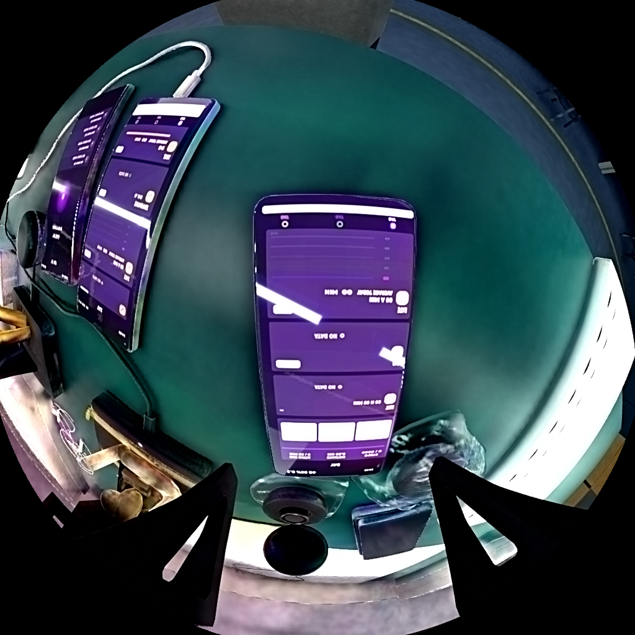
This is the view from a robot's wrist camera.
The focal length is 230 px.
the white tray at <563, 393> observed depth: 10.9cm
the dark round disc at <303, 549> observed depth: 12.4cm
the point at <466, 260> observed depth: 10.4cm
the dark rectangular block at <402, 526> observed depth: 14.5cm
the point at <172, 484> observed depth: 12.0cm
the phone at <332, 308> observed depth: 10.1cm
